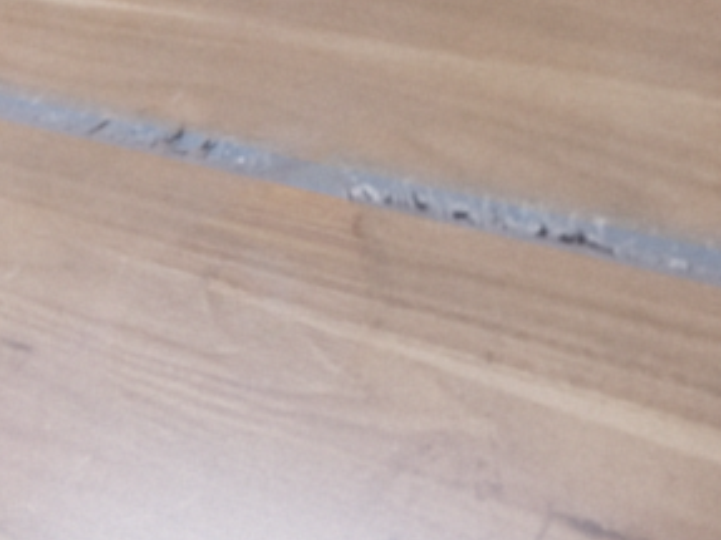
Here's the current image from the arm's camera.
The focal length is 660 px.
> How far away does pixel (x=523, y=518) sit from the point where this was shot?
Depth: 23 centimeters.
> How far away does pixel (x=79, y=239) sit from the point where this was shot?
Depth: 40 centimeters.
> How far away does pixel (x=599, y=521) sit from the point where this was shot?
Depth: 22 centimeters.
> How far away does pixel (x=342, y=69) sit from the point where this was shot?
Depth: 40 centimeters.
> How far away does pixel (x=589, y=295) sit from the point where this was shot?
Depth: 27 centimeters.
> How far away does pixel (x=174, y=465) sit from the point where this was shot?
Depth: 30 centimeters.
